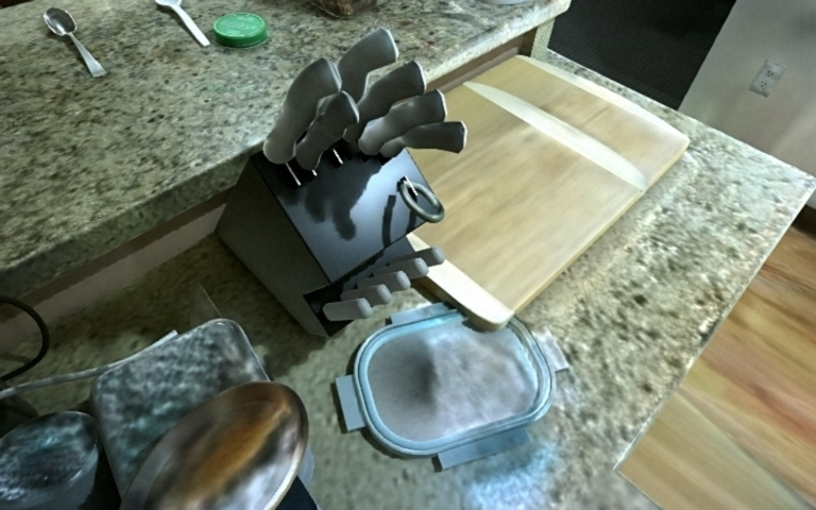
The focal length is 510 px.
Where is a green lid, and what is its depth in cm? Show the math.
Location: (241, 38)
Edge pixels: (213, 31), (267, 31)
Span in pixels = 267 - 213 = 54 px
Physical span: about 6.9 cm
Distance = focal length * physical span / span in pixels = 510 * 6.9 / 54 = 65.2 cm
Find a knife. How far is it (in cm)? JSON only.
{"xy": [326, 134], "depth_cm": 35.1}
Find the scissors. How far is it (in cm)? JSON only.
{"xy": [406, 188], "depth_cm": 42.6}
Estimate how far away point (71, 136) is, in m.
0.548
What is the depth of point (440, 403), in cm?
49.0
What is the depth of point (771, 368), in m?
1.516
